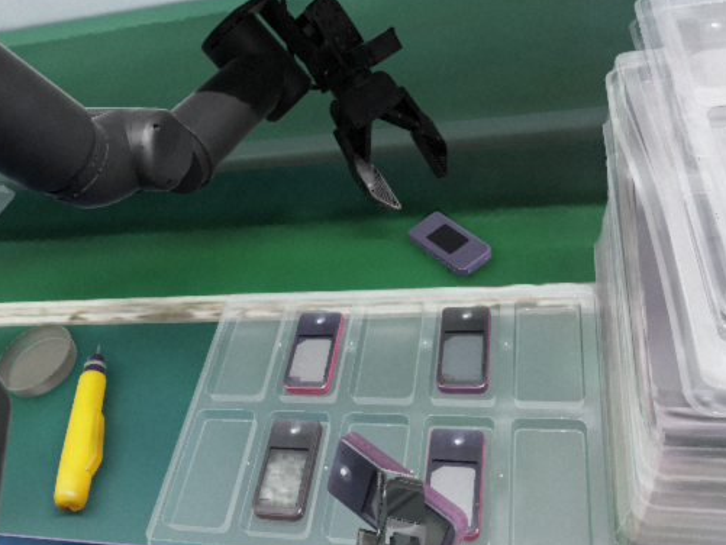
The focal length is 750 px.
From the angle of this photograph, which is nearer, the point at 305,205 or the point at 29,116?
the point at 29,116

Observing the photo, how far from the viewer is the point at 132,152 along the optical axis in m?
0.65

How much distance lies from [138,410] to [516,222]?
53.4cm

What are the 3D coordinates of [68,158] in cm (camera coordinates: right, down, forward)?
(-23.5, -9.1, 58.4)

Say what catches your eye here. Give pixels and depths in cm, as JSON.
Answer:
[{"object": "stacked tray", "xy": [696, 441], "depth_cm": 46.3}, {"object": "phone housing", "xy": [286, 480], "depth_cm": 75.2}]

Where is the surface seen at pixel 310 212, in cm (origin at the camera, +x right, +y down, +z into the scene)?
(-7.7, -8.8, 109.1)

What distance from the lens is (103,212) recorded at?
3.952 feet

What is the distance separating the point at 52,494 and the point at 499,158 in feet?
2.40

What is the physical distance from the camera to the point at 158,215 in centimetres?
116.6

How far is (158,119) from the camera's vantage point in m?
0.66

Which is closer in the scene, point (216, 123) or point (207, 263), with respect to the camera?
point (216, 123)

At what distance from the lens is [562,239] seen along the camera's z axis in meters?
0.95

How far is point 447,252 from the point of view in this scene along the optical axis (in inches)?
37.46

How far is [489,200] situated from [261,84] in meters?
0.36

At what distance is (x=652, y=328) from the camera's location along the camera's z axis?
1.532ft

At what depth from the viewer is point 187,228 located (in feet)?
3.70

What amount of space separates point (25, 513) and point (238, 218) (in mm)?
505

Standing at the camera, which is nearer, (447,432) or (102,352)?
(447,432)
